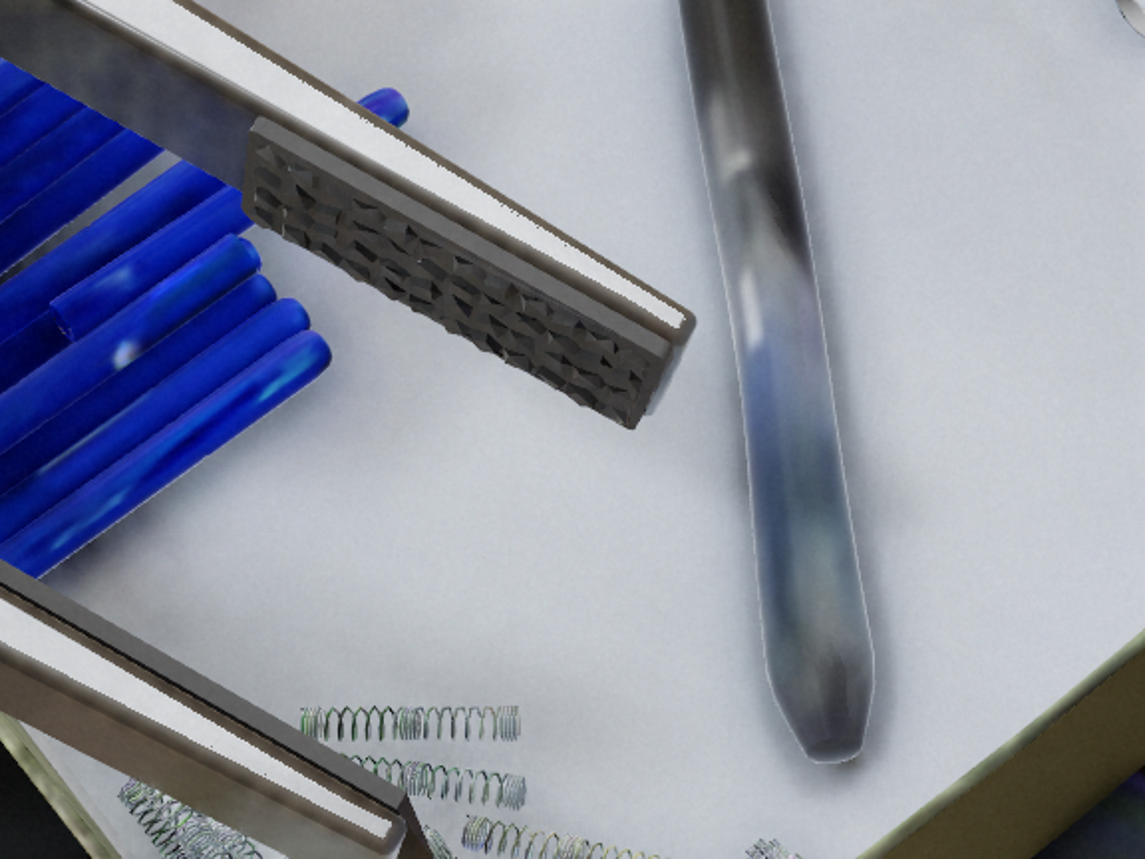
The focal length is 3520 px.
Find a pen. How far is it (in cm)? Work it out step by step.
Position in the image: (835, 645)
Edges: (739, 384), (830, 372)
Span in pixels = sqrt((830 - 739)^2 + (384 - 372)^2) = 92 px
True span: about 1.1 cm
Depth = focal length * true span / span in pixels = 3520 * 1.1 / 92 = 42.1 cm
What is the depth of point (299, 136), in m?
0.366
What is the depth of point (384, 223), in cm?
37.0
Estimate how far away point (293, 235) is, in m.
0.385
